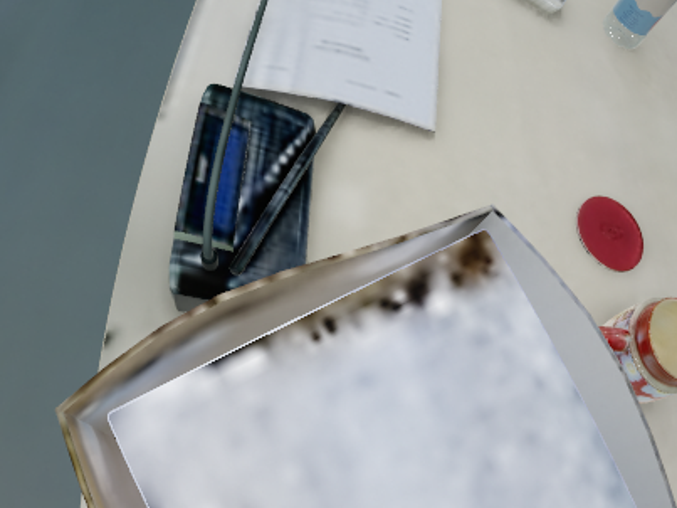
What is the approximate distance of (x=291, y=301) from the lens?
297 mm

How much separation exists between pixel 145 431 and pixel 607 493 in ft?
0.72

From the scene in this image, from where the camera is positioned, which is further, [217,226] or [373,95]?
[373,95]

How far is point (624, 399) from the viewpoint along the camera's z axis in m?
0.28

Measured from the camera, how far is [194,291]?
1.417ft

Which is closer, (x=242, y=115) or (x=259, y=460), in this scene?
(x=259, y=460)

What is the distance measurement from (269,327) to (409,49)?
16.52 inches

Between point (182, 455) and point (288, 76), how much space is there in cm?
42.0

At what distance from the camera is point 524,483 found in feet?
0.79

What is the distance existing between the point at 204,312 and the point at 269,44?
16.30 inches

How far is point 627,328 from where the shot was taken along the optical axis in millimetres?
457

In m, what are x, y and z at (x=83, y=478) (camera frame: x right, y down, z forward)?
(-0.110, 0.092, 0.215)

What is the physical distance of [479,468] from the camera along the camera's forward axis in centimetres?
24.3

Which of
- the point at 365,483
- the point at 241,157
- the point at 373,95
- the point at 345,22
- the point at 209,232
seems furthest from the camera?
the point at 345,22

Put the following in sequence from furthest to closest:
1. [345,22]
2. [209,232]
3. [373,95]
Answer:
[345,22] > [373,95] > [209,232]

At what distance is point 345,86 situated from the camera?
1.866 ft

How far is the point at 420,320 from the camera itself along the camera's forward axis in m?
0.27

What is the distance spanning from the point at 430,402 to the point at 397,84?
0.42 meters

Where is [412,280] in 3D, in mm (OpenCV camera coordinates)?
(35, 12, 272)

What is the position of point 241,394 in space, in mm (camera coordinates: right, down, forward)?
(-44, 62, 251)

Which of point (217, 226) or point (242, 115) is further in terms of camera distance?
point (242, 115)

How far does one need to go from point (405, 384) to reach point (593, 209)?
0.43m

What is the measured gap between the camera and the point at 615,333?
0.45 m
